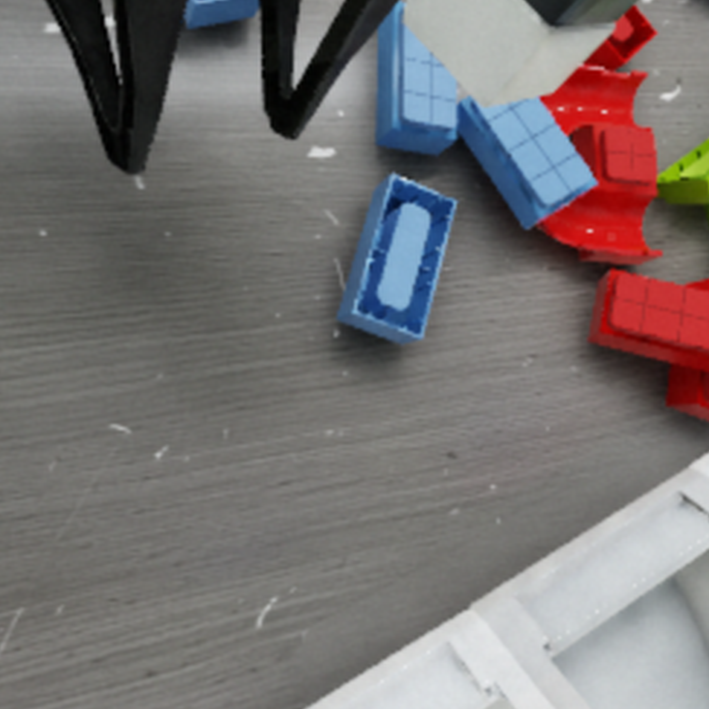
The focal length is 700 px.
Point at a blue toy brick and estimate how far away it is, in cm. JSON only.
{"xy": [405, 260], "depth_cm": 29.0}
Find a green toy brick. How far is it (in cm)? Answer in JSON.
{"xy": [681, 184], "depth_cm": 35.0}
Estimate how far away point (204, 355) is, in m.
0.279
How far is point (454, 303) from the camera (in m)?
0.319
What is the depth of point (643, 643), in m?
0.308
